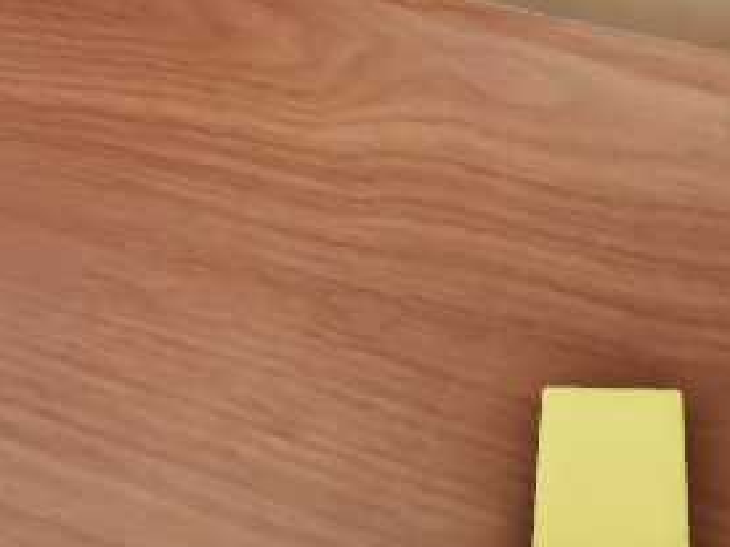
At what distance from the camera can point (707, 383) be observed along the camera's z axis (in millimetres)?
124

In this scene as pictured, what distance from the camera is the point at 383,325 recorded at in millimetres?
158

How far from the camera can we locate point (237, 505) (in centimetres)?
15.5

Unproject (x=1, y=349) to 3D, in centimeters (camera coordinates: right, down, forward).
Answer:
(-7.5, 1.4, 19.1)

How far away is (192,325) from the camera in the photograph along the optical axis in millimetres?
176

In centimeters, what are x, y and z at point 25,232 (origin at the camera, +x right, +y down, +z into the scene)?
(-7.8, -1.4, 20.4)

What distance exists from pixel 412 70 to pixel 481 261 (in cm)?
6.8

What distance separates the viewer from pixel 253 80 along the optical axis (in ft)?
0.662

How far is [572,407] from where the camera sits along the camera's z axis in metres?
0.119

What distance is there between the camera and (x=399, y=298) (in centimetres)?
15.9

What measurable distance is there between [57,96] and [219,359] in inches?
4.15

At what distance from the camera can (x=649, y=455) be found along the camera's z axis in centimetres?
11.1

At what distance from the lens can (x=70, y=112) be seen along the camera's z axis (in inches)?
8.56

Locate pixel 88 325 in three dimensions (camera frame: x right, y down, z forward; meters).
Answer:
(-0.057, 0.009, 0.185)
